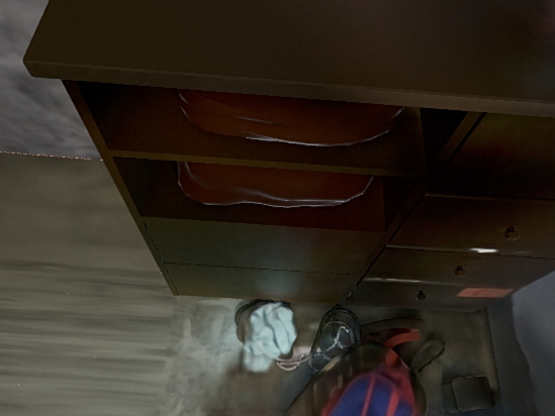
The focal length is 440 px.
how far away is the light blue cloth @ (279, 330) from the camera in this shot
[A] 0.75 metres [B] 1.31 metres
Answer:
B
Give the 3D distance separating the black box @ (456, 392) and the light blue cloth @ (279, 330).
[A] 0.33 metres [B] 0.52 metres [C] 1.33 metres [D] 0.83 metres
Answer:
B
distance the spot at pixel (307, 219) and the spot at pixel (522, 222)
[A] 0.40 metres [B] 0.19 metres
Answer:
A
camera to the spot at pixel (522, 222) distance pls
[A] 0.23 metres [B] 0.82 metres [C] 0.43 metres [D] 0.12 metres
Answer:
B
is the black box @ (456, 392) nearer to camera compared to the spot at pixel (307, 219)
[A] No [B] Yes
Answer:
A
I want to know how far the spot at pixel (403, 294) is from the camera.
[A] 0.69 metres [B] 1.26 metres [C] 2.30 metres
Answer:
B
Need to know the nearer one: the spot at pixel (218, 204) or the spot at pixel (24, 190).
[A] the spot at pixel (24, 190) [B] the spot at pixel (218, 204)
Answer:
B
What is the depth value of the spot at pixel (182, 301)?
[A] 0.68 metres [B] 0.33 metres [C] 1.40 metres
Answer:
C
